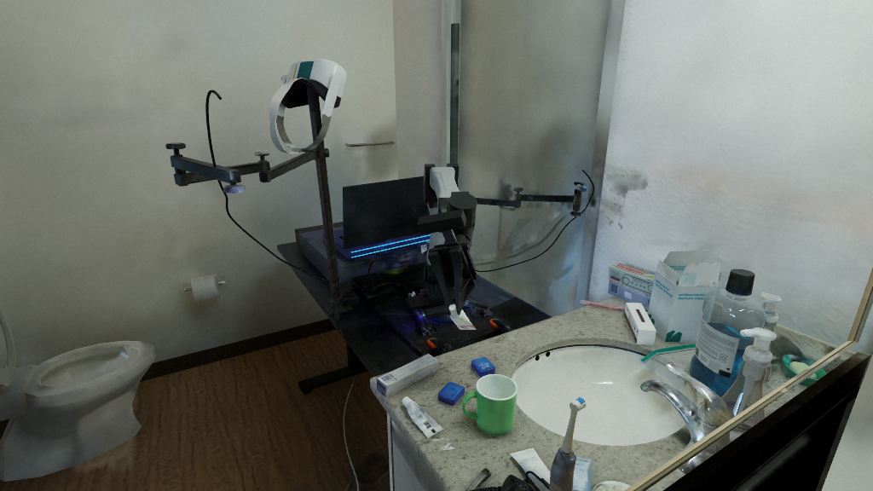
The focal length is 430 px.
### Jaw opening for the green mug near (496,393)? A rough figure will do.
0.10 m

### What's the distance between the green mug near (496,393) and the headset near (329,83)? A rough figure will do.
0.88 m

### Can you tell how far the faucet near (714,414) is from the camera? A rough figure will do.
0.73 m

